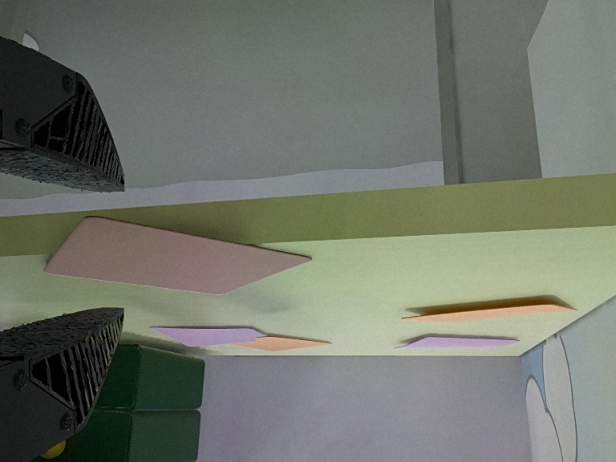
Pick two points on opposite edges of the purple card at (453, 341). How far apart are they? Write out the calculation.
Actual span ≈ 10.3 cm
Endpoints: (412, 342), (519, 341)
Span in the image = √((519 - 412)² + (342 - 341)²) = 107 px
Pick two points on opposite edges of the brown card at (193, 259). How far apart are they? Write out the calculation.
Actual span ≈ 9.8 cm
Endpoints: (62, 243), (283, 271)
Span in the image = √((283 - 62)² + (271 - 243)²) = 223 px
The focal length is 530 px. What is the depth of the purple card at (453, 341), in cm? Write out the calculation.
Depth = focal length × actual span / span in the image = 530 × 10.3 / 107 = 51.0 cm
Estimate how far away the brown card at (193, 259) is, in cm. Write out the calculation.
Depth = focal length × actual span / span in the image = 530 × 9.8 / 223 = 23.3 cm
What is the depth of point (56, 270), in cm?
26.0
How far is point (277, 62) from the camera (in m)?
1.338
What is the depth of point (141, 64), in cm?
135.7
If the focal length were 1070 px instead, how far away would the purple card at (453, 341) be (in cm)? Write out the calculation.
Depth = focal length × actual span / span in the image = 1070 × 10.3 / 107 = 103.0 cm
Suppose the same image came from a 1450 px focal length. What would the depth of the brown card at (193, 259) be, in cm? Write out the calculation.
Depth = focal length × actual span / span in the image = 1450 × 9.8 / 223 = 63.7 cm
